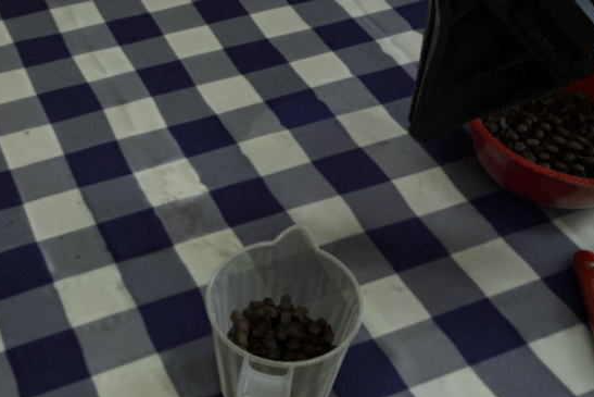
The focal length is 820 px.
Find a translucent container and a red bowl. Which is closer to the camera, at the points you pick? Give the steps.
Translucent container: at (277, 386), depth ~ 41.0 cm
Red bowl: at (584, 196), depth ~ 56.2 cm
Depths: 41.0 < 56.2
Answer: translucent container
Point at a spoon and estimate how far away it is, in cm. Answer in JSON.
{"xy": [591, 284], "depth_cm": 53.9}
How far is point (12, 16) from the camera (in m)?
0.765
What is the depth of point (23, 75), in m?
0.705
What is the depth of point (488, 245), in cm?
57.8
